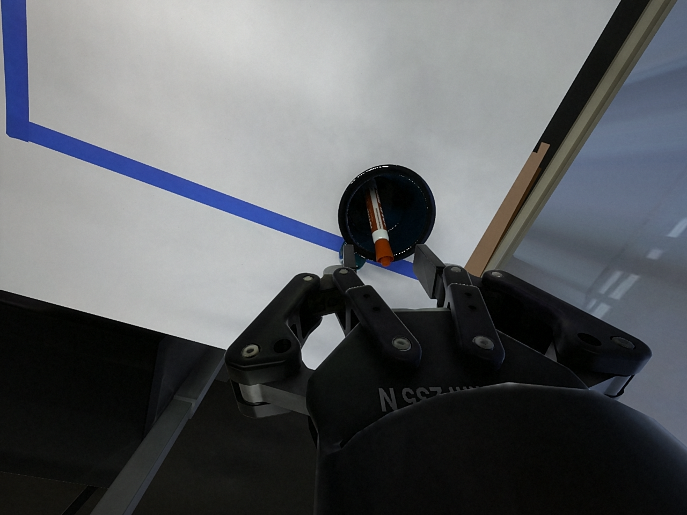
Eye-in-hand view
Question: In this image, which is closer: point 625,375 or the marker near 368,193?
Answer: point 625,375

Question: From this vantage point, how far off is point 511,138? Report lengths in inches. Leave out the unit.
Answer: 12

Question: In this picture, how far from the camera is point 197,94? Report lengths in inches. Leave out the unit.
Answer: 11

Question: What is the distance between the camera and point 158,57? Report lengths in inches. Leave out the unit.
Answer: 11

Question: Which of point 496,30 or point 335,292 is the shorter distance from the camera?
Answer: point 335,292

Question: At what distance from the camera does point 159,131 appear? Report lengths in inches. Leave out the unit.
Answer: 12

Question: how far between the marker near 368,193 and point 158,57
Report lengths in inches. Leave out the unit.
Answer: 11

